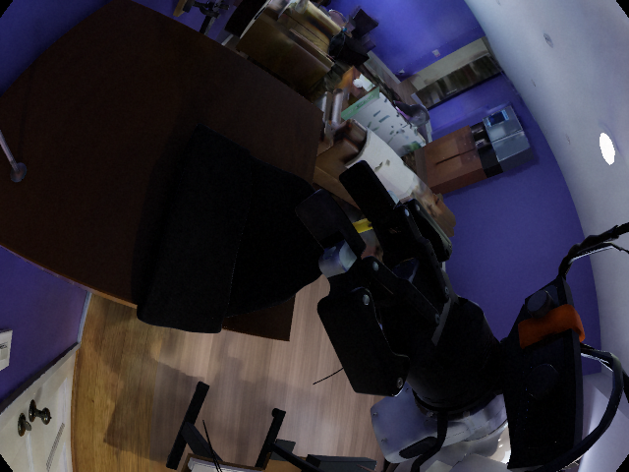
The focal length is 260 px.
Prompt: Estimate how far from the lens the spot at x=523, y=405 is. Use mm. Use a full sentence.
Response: The distance between the lens and the spot at x=523, y=405 is 97 mm.

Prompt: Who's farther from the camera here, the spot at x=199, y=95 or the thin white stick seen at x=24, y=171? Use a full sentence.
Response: Comparing the spot at x=199, y=95 with the thin white stick seen at x=24, y=171, the object at greater depth is the spot at x=199, y=95.

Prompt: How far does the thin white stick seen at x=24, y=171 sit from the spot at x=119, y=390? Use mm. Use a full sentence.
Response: The vector from the spot at x=119, y=390 to the thin white stick seen at x=24, y=171 has a length of 1615 mm.

